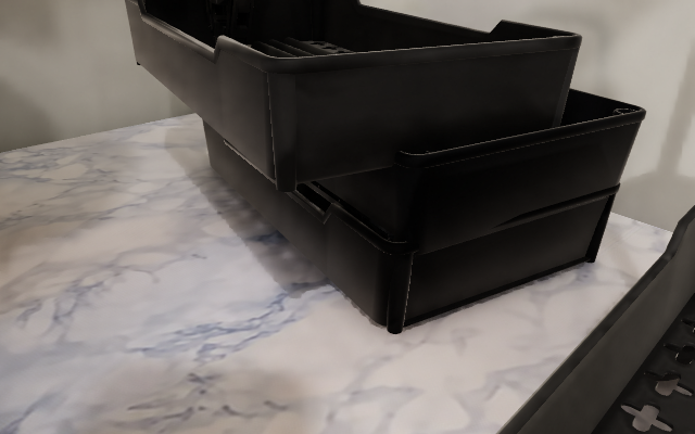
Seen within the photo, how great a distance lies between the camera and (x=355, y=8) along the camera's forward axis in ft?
1.805

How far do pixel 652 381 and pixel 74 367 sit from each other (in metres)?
0.292

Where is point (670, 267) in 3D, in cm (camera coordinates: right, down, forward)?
(13.9, 2.2, 25.5)

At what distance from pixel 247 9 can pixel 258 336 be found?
26.7cm

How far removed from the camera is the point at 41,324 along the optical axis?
1.193 ft

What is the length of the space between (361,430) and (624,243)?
0.298 metres

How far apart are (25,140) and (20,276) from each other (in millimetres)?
339

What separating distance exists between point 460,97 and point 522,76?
1.69 inches

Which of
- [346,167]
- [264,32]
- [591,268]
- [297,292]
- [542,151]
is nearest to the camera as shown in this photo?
[346,167]

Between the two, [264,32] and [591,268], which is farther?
[264,32]

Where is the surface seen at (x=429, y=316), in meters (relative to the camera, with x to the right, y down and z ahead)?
(0.051, 0.062, 0.371)

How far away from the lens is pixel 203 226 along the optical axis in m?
0.489

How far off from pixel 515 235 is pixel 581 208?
0.061 m

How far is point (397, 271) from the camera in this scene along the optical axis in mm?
338

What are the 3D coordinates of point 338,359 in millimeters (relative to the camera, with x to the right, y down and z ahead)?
(-5, 82, 340)

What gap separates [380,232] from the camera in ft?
1.154

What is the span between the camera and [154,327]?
0.364 metres

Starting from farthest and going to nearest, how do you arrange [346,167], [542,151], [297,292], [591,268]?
[591,268] > [297,292] > [542,151] > [346,167]

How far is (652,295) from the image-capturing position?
0.794 ft

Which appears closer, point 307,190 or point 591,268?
point 591,268

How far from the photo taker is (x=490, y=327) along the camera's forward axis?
14.65 inches

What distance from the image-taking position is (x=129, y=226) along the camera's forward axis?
0.486 metres
